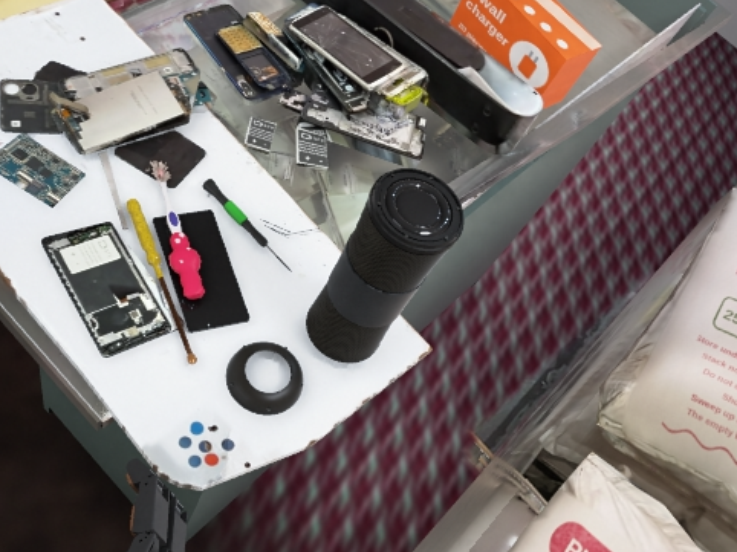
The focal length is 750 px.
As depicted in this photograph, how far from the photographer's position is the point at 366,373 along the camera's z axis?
82.3 centimetres

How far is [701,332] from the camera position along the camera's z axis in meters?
1.530

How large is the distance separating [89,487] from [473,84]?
1300 millimetres

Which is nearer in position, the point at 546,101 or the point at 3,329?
the point at 546,101

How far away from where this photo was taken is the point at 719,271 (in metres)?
1.652

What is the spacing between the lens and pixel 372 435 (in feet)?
6.663

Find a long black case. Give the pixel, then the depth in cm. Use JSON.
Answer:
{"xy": [451, 92], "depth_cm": 106.5}

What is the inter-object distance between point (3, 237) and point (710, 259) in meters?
1.454

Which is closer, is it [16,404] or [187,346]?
[187,346]

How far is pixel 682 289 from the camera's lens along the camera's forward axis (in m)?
1.623

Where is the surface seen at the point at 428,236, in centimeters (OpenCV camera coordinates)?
(5.1, -3.3, 63.5)

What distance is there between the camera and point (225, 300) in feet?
2.658

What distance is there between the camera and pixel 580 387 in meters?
1.807

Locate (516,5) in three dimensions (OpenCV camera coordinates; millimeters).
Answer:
(214, -392, 1109)

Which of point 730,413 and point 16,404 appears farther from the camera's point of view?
point 16,404

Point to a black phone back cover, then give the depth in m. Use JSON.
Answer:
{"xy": [17, 109], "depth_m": 0.855}

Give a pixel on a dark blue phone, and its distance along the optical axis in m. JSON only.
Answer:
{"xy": [213, 17], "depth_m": 1.048}

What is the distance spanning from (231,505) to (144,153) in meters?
1.170

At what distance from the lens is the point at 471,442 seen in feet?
6.946

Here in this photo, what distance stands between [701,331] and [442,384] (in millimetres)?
824

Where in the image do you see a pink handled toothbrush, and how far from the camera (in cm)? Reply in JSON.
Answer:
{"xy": [188, 257], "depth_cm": 80.1}

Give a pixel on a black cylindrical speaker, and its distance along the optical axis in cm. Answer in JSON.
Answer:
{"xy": [357, 292], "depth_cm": 70.2}
